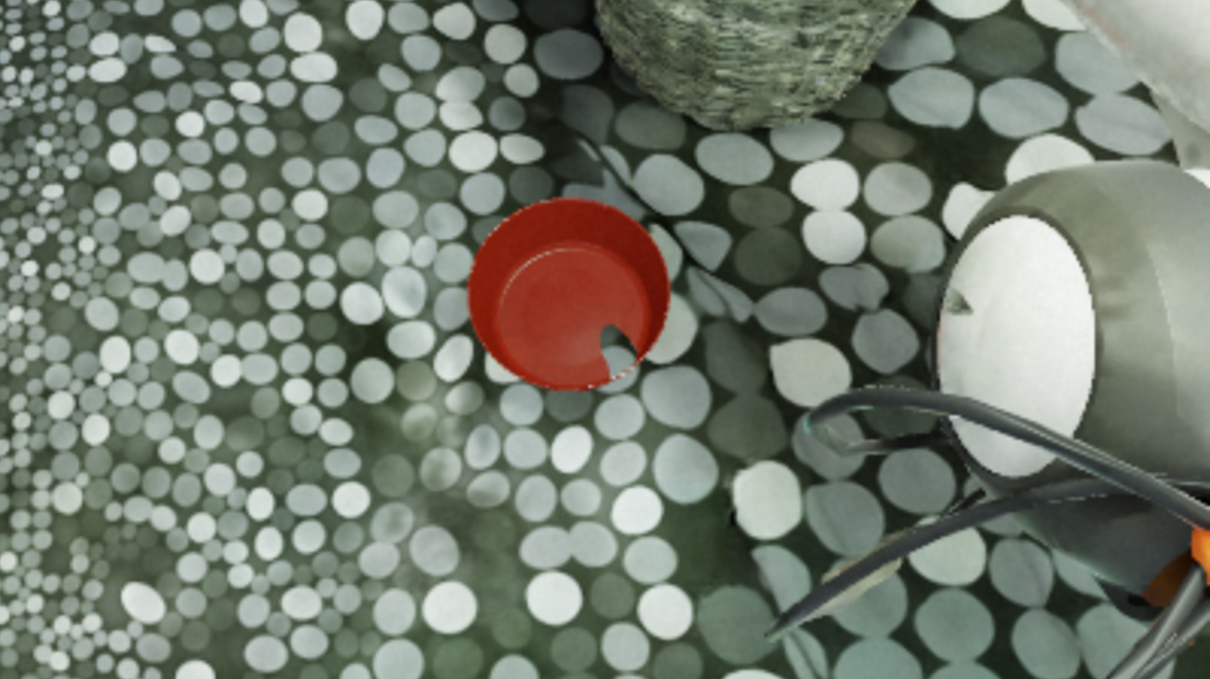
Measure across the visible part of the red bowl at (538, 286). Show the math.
Physical span ≈ 11.7 cm
Opposite edges: (499, 363), (637, 224)
Apparent span = √((637 - 499)² + (363 - 224)²) = 196 px
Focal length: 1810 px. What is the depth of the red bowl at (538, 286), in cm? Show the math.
Distance from the camera = focal length × physical span / apparent span = 1810 × 11.7 / 196 = 108.0 cm
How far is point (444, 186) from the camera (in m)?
1.163
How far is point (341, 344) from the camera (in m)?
1.134
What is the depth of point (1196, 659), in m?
0.992
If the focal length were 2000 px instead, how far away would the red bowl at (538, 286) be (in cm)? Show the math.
Distance from the camera = focal length × physical span / apparent span = 2000 × 11.7 / 196 = 119.4 cm
